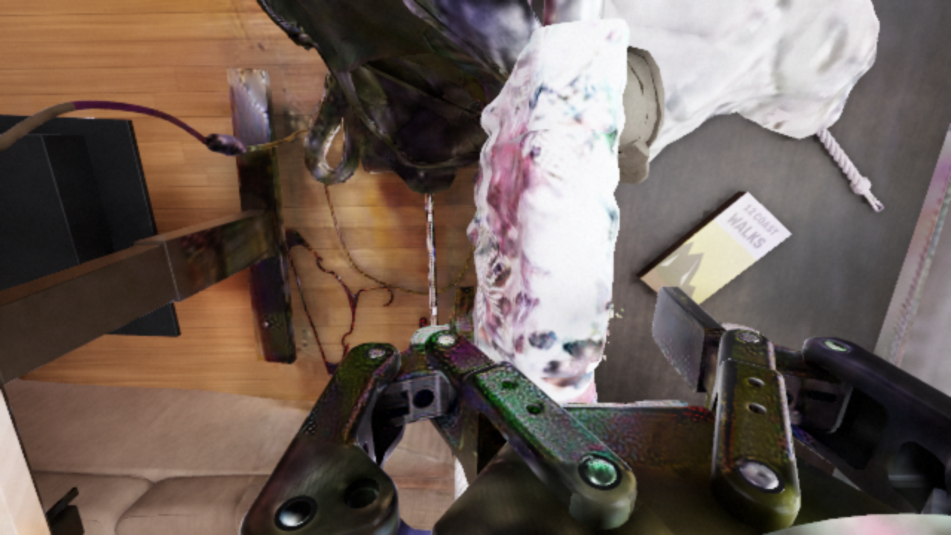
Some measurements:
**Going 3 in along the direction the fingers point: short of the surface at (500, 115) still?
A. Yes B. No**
B. No

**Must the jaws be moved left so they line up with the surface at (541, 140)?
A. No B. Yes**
B. Yes

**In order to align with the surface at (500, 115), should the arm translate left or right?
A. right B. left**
B. left

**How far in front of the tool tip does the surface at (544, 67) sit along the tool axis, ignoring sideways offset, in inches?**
0.5 in

